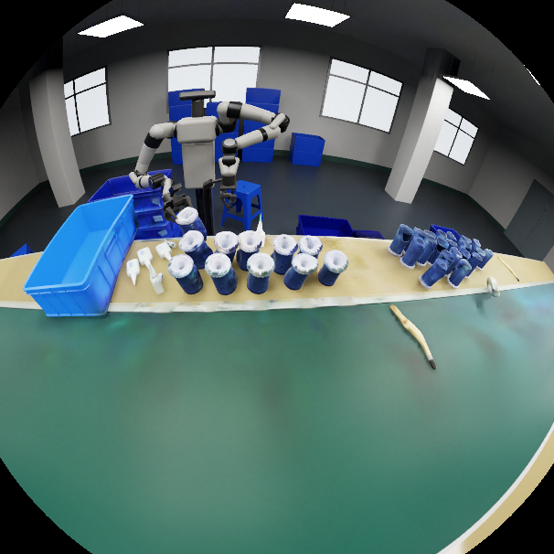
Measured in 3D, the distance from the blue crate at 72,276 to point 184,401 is 0.80 m.
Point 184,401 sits 0.53 m from the camera.
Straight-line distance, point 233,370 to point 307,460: 0.33 m.
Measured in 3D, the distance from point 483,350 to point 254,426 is 1.06 m.
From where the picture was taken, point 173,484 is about 0.36 m away.
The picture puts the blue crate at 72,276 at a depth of 0.75 m.
